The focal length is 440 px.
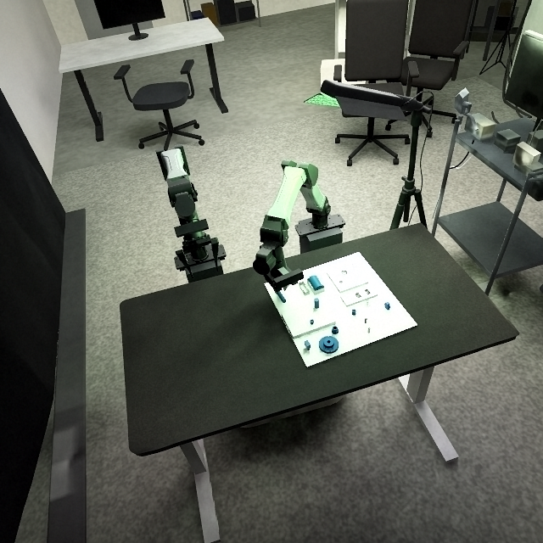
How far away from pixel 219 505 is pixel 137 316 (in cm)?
94.0

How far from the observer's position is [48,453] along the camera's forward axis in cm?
210.9

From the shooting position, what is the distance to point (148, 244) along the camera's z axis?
3.166 meters

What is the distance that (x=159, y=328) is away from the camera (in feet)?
4.881

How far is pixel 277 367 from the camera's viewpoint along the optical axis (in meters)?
1.334

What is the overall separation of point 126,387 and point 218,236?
192.4 centimetres

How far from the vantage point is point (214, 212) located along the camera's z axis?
337.0cm

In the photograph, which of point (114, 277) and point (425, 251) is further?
point (114, 277)

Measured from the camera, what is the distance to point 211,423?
122.5cm

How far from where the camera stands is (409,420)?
205.9 cm

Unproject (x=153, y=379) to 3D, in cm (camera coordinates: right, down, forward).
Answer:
(-36.1, 33.2, 134.6)

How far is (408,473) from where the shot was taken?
74.44 inches

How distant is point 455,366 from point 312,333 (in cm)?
119.5

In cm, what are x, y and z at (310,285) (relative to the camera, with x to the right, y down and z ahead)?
(13.6, 4.9, 154.0)

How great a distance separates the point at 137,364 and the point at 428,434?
1.372m

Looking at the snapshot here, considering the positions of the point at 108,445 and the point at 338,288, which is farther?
the point at 108,445

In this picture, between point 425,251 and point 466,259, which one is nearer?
point 425,251

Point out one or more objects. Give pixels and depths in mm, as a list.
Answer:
- white task board (345,293): 1501 mm
- light stand (350,103): 1075 mm
